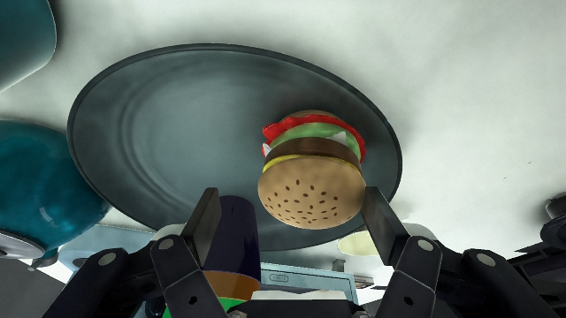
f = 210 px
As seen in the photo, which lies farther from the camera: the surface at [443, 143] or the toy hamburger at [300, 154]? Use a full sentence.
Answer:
Between the surface at [443, 143] and the toy hamburger at [300, 154], the greater distance from the camera belongs to the surface at [443, 143].
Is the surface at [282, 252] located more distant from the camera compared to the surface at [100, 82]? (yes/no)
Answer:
Yes.
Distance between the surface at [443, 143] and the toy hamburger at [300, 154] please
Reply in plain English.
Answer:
Straight-line distance, the surface at [443, 143] to the toy hamburger at [300, 154]: 14 centimetres.
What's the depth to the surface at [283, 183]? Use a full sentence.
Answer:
The surface at [283, 183] is at a depth of 12 centimetres.
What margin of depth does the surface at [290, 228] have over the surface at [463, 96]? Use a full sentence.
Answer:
The depth of the surface at [290, 228] exceeds that of the surface at [463, 96] by 12 centimetres.
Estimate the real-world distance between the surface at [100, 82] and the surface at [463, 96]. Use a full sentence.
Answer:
The distance of the surface at [100, 82] from the surface at [463, 96] is about 22 centimetres.
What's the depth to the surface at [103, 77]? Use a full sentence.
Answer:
The range from the camera to the surface at [103, 77] is 10 centimetres.
